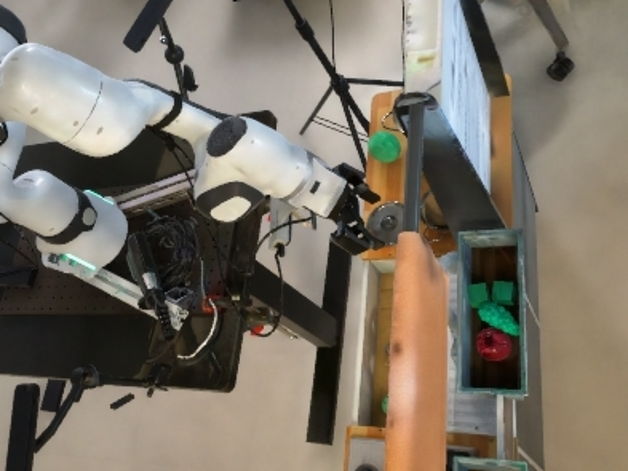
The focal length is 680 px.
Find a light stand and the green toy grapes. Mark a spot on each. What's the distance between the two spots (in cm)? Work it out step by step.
Light stand: pixel (309, 32), depth ≈ 164.9 cm
Green toy grapes: pixel (491, 316), depth ≈ 104.4 cm
Gap across the image ≈ 63.8 cm
Depth gap = 164.9 - 104.4 = 60.5 cm
Total distance = √(gap across the image² + depth gap²) = √(63.8² + 60.5²) = 87.9 cm
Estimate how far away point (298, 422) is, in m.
1.89
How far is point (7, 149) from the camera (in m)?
1.17
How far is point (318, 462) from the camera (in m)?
1.82
